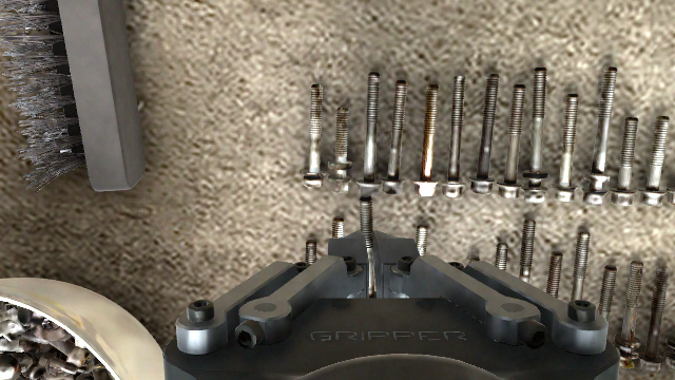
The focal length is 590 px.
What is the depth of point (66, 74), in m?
0.217
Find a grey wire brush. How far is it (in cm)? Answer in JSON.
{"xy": [105, 113], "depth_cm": 21.8}
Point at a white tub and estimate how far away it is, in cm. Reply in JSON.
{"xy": [96, 322], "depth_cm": 20.9}
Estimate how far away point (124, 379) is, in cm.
19.3
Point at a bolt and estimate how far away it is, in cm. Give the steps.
Location: (317, 179)
Edge pixels: (313, 84), (313, 186)
Apparent size = 186 - 84 = 102 px
Real size ≈ 4.3 cm
Distance from the camera = focal length × real size / apparent size = 590 × 4.3 / 102 = 24.9 cm
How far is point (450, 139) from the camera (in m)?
0.248
